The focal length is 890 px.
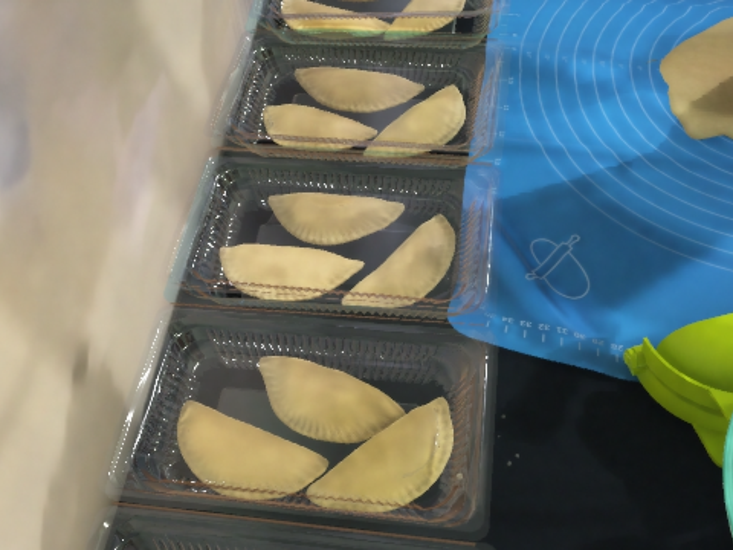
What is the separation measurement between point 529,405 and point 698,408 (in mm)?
84

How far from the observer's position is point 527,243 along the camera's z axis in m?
0.543

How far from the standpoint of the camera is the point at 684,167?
571 mm

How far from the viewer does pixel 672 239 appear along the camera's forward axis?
53.8 cm

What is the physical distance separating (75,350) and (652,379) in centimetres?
28.9

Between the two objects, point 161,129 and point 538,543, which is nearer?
point 538,543

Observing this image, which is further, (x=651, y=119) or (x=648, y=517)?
(x=651, y=119)

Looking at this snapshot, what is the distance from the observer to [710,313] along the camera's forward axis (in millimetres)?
505

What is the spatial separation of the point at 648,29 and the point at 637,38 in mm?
13

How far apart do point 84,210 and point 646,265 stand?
319 millimetres

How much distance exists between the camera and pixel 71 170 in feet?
1.294

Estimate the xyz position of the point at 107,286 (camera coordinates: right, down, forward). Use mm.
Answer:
(-129, 6, 441)

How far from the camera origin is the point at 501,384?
488 mm

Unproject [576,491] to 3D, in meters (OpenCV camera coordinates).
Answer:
(0.105, 0.108, 0.450)

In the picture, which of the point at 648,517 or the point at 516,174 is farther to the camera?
the point at 516,174

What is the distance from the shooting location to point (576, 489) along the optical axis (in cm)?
45.0

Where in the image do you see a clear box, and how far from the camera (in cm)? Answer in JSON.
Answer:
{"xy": [390, 237], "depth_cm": 52.8}

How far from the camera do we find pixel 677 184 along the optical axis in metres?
0.563
